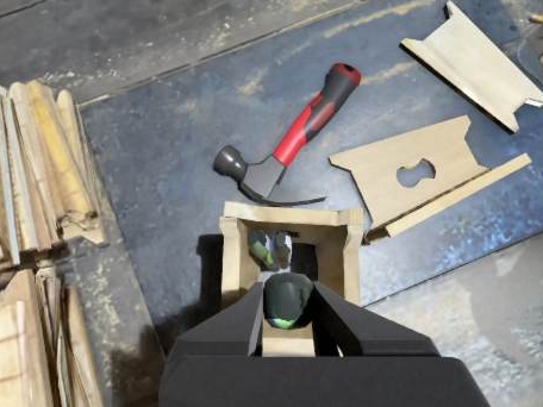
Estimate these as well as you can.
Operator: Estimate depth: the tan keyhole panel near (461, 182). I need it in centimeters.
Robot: 45.8 cm
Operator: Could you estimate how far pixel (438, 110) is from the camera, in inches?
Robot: 19.0 in
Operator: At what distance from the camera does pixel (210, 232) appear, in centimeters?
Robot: 45.5 cm
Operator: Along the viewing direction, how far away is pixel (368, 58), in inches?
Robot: 19.4 in
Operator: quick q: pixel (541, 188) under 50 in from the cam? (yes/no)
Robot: yes
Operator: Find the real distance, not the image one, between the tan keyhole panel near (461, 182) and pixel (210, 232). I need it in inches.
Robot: 10.6 in
